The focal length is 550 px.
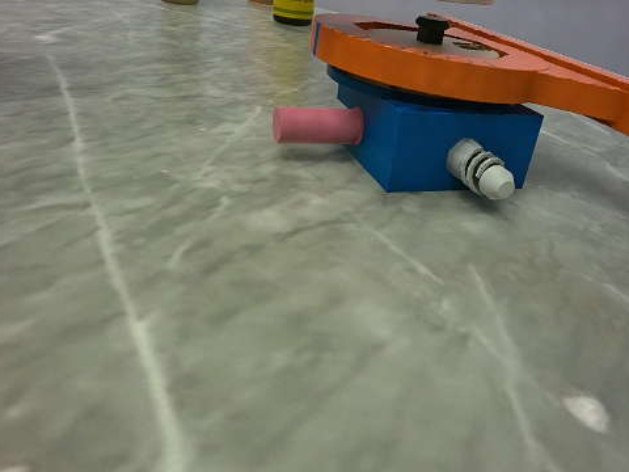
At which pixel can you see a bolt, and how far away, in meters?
[484,168], 0.183 meters

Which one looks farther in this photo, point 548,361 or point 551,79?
point 551,79

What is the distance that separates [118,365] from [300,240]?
6.6cm

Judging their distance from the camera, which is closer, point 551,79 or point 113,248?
point 113,248

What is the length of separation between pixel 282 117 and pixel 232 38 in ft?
0.817

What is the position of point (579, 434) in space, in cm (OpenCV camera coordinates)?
(5.2, 3.9, 10.5)

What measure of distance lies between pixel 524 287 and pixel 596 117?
8.1cm

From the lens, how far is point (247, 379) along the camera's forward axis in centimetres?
11.0

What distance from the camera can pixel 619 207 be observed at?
210 mm

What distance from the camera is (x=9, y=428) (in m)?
0.096

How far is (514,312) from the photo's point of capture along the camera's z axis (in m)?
0.140

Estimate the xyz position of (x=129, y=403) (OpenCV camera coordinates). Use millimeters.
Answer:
(-34, 30, 103)

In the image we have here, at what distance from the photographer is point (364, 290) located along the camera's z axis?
14.2 cm

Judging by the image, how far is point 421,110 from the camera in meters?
0.187

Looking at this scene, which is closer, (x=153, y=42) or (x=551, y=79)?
(x=551, y=79)

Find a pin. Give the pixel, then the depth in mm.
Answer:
(329, 118), 211 mm

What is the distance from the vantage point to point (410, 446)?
0.325ft

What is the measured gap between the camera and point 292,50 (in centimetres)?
41.2

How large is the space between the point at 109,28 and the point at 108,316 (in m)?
0.341
